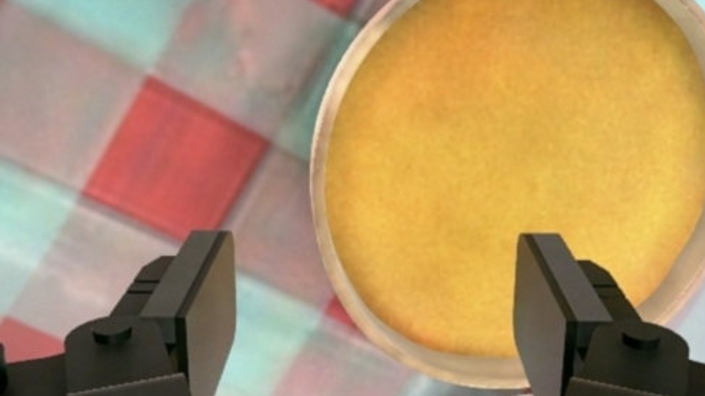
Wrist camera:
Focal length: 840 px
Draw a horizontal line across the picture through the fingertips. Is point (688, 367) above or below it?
Below.

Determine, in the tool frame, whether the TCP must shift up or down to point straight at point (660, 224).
Down.

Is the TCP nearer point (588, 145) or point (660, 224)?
Point (588, 145).

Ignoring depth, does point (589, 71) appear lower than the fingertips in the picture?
No.

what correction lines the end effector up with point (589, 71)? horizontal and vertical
55 mm right, 26 mm up.

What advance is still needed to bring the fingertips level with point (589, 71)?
75 mm.

